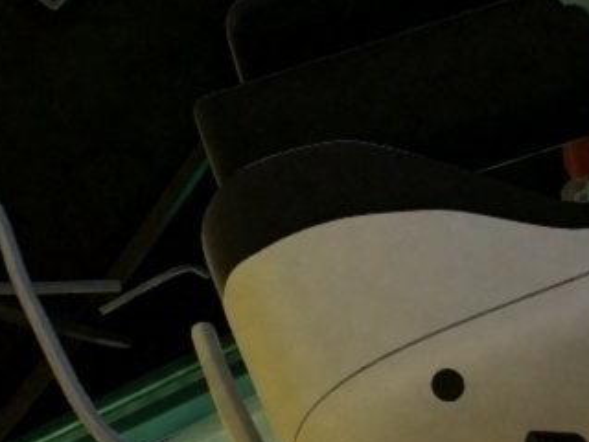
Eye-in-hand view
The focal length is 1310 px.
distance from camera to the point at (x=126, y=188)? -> 46.9cm
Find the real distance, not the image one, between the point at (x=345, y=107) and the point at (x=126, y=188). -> 11.4cm
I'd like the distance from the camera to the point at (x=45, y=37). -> 43.6cm
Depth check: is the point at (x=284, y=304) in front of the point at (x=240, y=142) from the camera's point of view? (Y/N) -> Y
